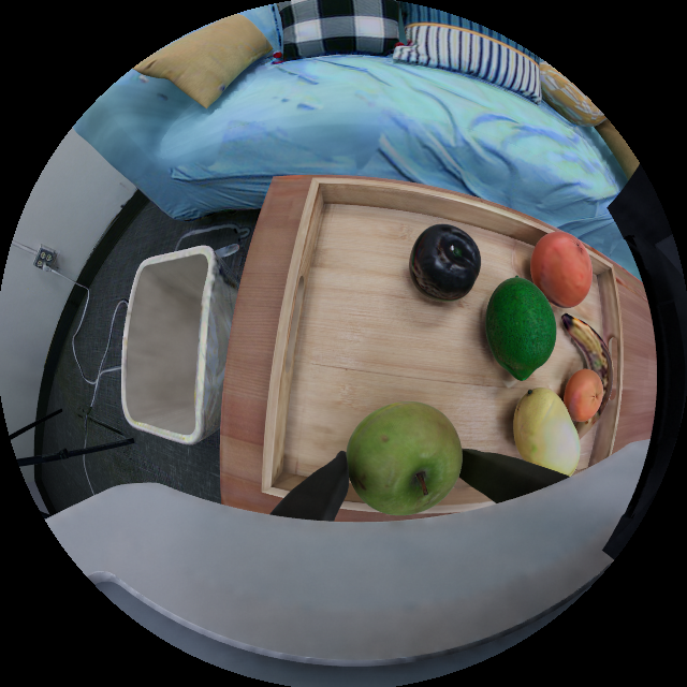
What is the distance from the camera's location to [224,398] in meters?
0.21

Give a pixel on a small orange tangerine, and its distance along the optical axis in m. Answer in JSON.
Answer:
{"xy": [584, 400], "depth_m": 0.149}

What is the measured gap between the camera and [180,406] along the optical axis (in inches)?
17.92

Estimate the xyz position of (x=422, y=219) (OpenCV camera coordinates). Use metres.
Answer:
(0.082, -0.128, 0.216)

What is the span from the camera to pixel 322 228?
22.0 cm

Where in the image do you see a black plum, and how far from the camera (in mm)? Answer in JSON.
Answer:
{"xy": [451, 278], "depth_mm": 155}

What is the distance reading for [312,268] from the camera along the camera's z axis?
0.707 ft

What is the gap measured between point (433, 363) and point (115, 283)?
1409mm

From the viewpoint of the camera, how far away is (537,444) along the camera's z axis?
141 millimetres

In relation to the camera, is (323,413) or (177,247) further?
(177,247)

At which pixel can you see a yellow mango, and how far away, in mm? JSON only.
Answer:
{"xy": [532, 420], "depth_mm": 147}

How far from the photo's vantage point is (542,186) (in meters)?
0.31

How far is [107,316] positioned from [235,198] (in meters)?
0.96

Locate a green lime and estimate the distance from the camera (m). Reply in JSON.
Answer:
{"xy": [534, 325], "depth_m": 0.138}

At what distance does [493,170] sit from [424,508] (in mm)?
569

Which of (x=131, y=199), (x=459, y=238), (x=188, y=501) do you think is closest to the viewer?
(x=188, y=501)

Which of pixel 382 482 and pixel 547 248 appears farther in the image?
pixel 547 248

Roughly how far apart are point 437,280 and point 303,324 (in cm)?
11.9

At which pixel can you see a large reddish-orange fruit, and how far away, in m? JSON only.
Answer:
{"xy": [561, 289], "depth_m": 0.152}

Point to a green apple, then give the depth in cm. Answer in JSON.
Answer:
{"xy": [398, 473], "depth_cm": 10.0}

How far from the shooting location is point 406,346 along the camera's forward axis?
20.3 cm

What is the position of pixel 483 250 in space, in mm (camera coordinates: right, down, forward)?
(147, -98, 209)

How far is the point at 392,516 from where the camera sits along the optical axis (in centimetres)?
18.9
